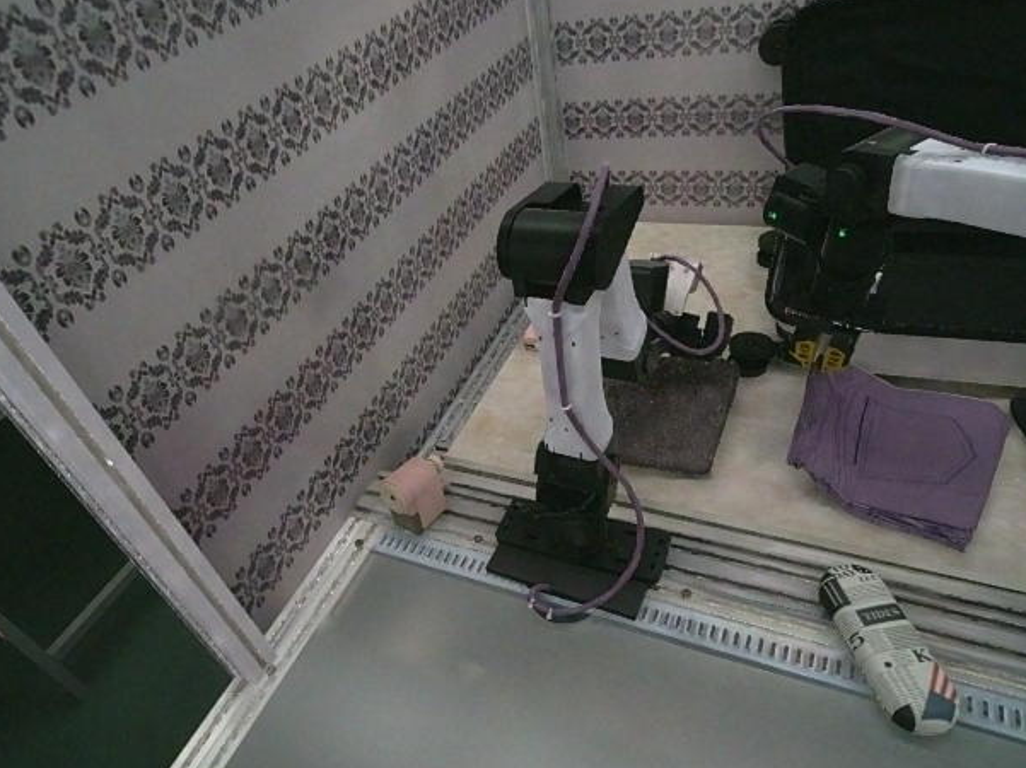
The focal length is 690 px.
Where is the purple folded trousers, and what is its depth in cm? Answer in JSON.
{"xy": [926, 483], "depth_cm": 79.2}
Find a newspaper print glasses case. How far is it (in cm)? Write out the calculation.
Pixel: (907, 678)
Endpoints: (859, 668), (916, 631)
Size in the image = sqrt((916 - 859)**2 + (668 - 631)**2) = 68 px
Physical size ~ 6.4 cm
Depth = focal length * physical size / size in the image = 690 * 6.4 / 68 = 64.9 cm
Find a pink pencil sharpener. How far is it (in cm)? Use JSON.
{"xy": [408, 500], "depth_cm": 84.2}
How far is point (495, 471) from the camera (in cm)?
96.4
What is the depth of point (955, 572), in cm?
72.5
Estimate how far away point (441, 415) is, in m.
1.136
